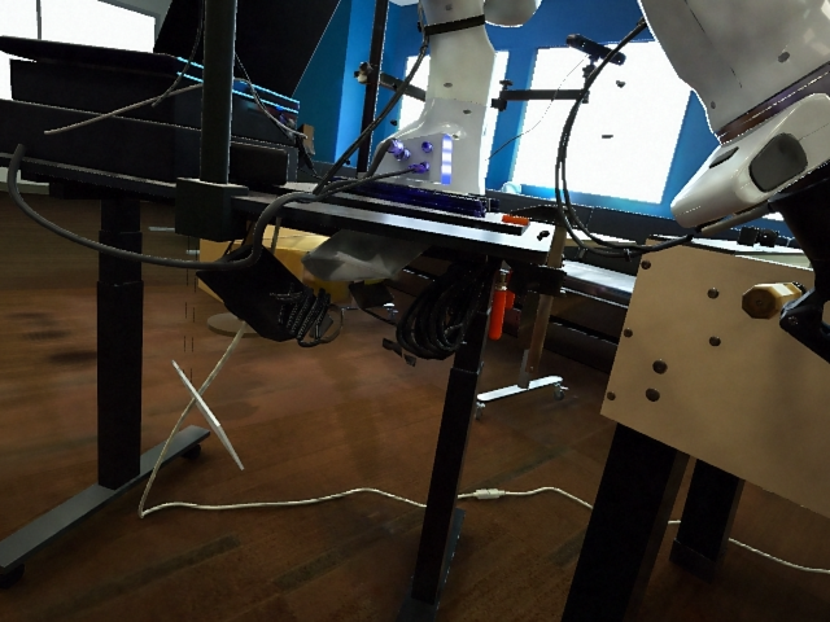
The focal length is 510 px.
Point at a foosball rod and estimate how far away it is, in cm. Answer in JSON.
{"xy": [767, 305], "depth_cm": 51.4}
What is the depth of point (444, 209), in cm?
78.6
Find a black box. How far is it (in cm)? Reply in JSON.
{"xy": [267, 163], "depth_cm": 70.5}
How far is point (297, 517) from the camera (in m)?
1.299
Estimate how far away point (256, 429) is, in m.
1.680
